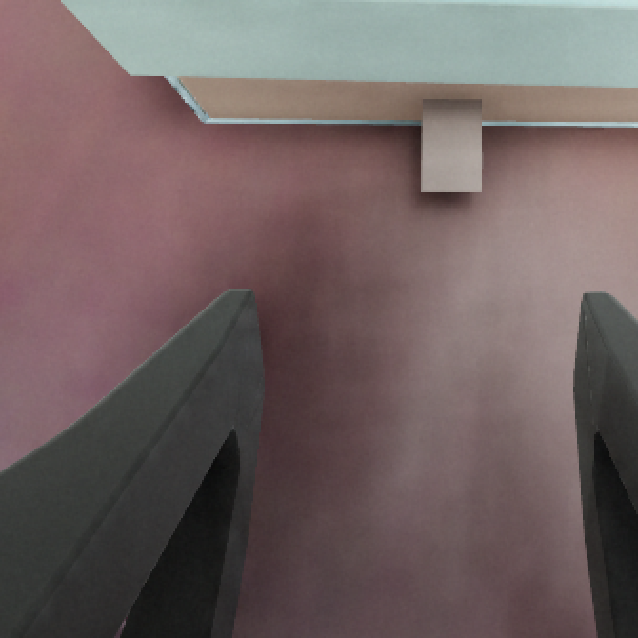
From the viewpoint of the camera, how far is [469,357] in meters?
0.188

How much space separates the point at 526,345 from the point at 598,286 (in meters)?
0.017

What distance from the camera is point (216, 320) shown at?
10.3 cm

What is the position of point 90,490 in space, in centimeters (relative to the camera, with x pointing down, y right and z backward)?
(1.1, -1.5, -7.4)

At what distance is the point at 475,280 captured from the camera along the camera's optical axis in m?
0.189

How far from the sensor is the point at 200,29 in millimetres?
137

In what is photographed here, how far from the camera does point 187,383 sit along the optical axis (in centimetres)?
8.9

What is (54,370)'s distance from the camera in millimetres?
196

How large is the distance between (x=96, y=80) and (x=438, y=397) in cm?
8.6

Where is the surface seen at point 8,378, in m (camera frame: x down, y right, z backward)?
(0.009, -0.053, -0.196)

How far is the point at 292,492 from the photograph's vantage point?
0.190m

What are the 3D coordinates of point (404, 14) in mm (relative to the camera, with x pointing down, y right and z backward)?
(-38, 10, -126)

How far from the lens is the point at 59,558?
0.217 feet

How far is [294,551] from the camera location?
0.620 feet
